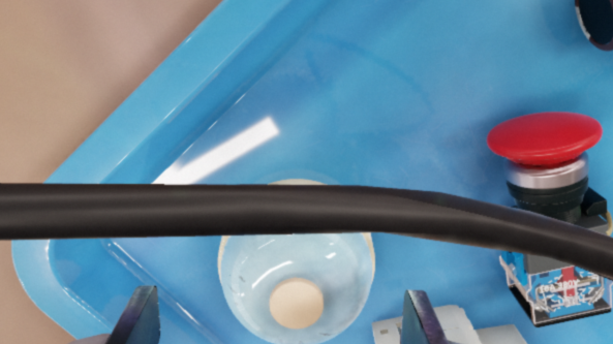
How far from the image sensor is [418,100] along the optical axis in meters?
0.215

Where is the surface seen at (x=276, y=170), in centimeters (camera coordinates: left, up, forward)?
(1.3, 0.1, 22.3)

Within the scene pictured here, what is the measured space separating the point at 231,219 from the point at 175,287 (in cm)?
20.1

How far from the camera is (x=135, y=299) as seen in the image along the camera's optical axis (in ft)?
0.559

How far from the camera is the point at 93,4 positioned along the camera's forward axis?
0.205 metres

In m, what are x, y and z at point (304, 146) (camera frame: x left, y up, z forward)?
(0.001, 0.011, 0.220)

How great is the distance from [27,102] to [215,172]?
0.271 ft

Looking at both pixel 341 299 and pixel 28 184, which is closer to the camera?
pixel 28 184

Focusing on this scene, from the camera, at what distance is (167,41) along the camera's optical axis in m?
0.210

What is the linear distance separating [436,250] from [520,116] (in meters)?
0.068

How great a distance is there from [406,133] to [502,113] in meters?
0.040

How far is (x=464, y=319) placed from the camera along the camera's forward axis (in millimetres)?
233

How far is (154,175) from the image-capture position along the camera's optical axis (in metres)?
0.223

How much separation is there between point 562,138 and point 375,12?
82mm

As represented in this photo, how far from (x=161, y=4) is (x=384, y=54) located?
9.0cm

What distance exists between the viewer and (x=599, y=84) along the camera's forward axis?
21.5 cm

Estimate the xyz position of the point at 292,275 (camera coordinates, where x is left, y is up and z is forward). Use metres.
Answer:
(0.005, -0.038, 0.195)

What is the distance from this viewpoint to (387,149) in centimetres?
22.1

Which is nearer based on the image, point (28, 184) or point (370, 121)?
point (28, 184)

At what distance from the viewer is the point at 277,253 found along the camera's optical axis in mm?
193
